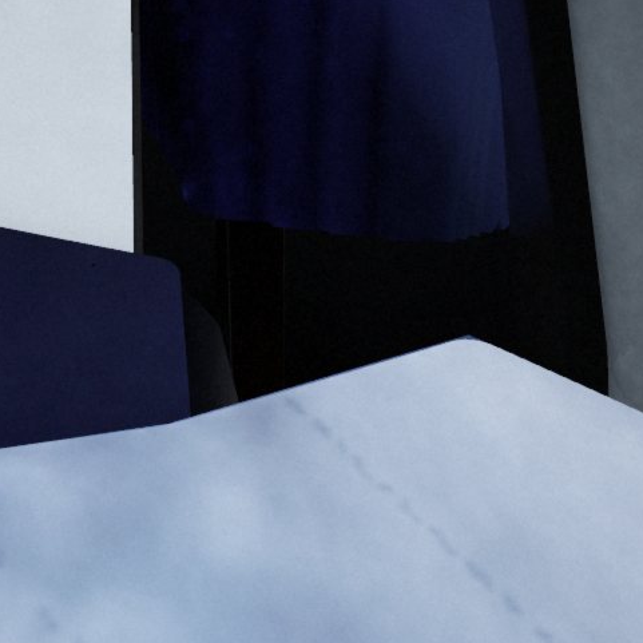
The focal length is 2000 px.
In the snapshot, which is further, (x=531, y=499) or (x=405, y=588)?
(x=531, y=499)

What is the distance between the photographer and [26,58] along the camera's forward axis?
0.473 meters

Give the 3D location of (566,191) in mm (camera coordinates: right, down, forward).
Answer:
(72, -38, 586)

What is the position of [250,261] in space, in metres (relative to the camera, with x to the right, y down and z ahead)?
(-0.038, -0.032, 1.079)

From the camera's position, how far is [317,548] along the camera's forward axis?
0.309 meters

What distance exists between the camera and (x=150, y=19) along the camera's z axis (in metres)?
0.977

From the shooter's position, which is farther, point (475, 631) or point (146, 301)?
point (146, 301)

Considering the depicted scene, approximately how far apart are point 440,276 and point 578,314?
999mm

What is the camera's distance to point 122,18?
48.7 centimetres

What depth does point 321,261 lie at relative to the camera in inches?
64.13

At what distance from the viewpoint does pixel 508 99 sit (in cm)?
70.4

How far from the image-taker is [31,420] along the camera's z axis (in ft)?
1.187

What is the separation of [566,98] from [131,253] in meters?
0.198

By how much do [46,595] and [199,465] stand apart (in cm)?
3.8

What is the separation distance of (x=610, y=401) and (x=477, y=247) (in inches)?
51.03

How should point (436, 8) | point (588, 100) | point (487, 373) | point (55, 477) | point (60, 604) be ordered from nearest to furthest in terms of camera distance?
point (60, 604) → point (55, 477) → point (487, 373) → point (588, 100) → point (436, 8)

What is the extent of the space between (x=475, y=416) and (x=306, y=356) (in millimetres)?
1195

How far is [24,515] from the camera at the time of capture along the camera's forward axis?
304mm

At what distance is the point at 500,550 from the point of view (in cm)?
31.6

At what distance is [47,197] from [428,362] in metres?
0.115

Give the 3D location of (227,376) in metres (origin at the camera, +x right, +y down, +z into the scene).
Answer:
(-0.019, 0.011, 0.413)

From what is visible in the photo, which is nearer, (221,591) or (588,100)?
(221,591)

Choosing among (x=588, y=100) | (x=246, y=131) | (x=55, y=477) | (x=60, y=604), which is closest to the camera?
(x=60, y=604)
